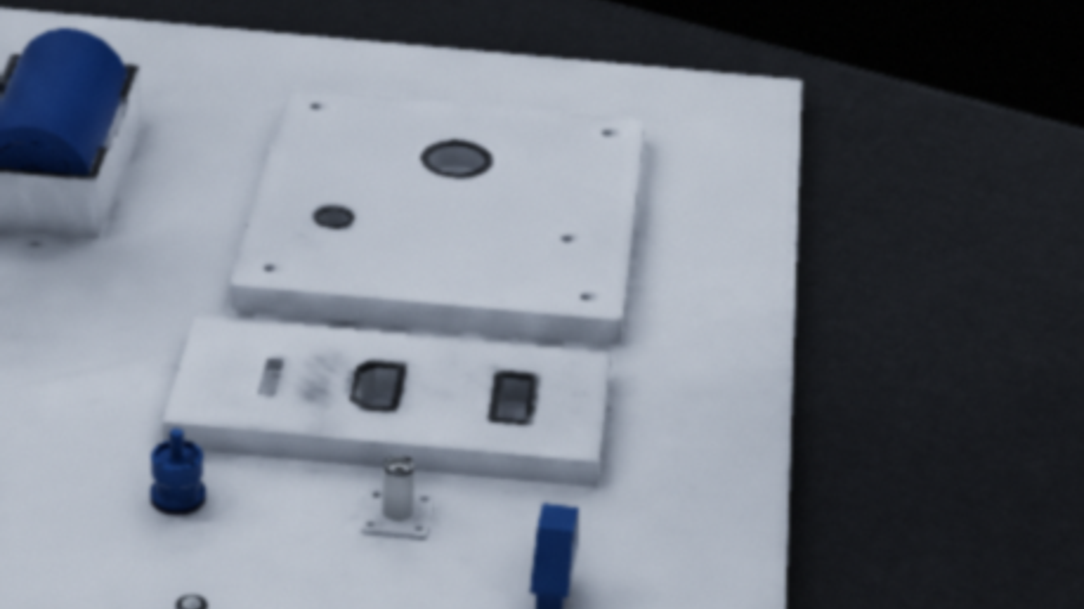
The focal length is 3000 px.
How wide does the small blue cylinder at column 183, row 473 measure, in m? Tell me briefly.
It's about 0.013m across.
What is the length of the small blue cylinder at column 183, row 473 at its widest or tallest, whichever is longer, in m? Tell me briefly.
Approximately 0.024m.
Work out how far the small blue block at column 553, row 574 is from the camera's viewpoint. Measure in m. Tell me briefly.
Somewhere near 0.739m.
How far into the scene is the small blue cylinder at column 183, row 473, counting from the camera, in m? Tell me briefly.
The small blue cylinder at column 183, row 473 sits about 0.765m away.
